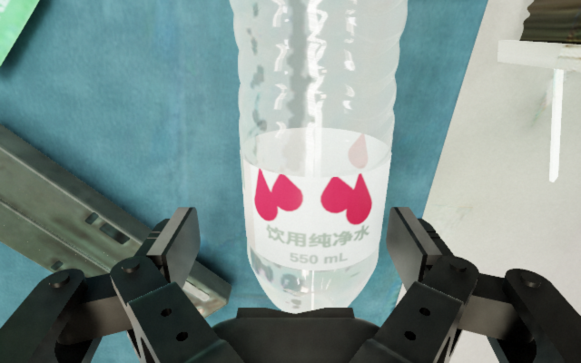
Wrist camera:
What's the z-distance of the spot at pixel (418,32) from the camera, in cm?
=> about 15.2cm
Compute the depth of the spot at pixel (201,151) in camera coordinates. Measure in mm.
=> about 179mm
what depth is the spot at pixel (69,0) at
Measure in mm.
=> about 149mm
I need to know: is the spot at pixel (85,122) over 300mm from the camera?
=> no
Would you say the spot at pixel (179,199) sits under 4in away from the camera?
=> no
